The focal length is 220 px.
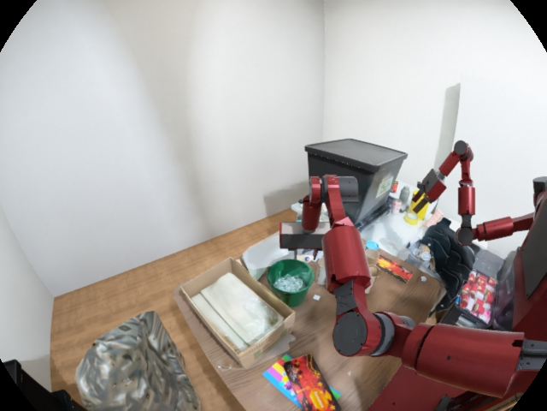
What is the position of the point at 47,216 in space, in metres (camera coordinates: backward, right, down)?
(-1.068, -1.851, 0.087)

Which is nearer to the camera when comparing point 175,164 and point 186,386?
point 186,386

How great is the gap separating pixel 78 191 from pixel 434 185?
7.202 ft

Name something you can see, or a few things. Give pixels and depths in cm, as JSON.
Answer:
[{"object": "green bucket", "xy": [292, 298], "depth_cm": 64.7}, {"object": "cardboard box", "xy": [249, 359], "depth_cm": 46.6}, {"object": "plastic bags", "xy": [239, 310], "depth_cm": 57.5}, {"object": "red patterned rectangle", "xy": [309, 378], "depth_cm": 44.9}]

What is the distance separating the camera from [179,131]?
1.612 meters

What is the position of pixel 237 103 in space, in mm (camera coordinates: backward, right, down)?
(-1828, -336, -945)

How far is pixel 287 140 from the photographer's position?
7.785 feet

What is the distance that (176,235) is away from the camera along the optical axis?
196.1 centimetres

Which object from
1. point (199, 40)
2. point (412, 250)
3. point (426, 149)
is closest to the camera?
point (412, 250)

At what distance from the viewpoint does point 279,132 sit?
2253mm

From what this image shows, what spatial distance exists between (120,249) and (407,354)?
214.3 centimetres

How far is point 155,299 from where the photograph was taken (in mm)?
1480

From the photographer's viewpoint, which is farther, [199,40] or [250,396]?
[199,40]

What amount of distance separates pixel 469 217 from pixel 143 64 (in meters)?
2.113

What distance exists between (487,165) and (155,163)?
8.702 ft

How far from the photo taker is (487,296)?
897 millimetres

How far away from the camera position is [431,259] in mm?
991

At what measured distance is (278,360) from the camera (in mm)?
510
